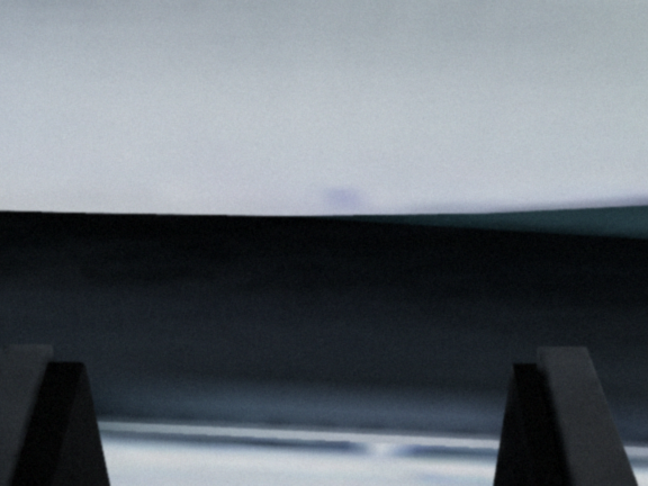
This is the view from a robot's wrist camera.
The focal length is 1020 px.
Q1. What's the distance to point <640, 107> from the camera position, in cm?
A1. Roughly 17.4 cm.

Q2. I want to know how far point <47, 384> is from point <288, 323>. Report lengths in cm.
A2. Around 10.3 cm.

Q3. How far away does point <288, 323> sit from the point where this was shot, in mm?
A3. 187 mm, roughly.

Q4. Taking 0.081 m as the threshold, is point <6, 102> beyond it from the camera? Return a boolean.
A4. true

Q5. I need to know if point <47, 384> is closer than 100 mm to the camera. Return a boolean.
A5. true

